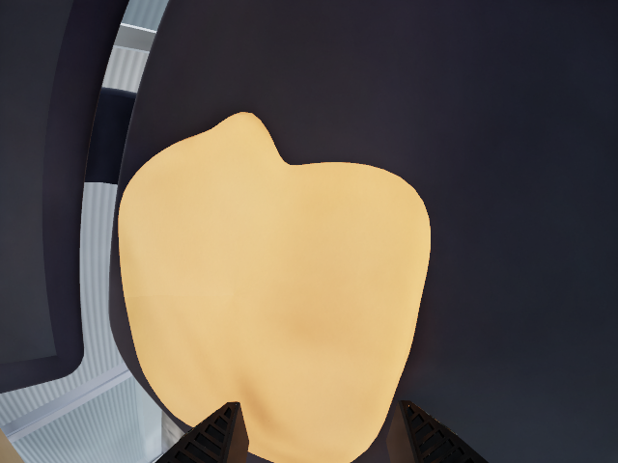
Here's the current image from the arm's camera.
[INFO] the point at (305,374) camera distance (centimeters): 15.6
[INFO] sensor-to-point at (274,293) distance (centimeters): 14.9
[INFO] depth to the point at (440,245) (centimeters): 11.8
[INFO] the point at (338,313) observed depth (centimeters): 13.9
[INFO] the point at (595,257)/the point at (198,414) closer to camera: point at (595,257)
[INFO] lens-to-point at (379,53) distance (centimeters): 11.0
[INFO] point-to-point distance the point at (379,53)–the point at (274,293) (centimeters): 11.6
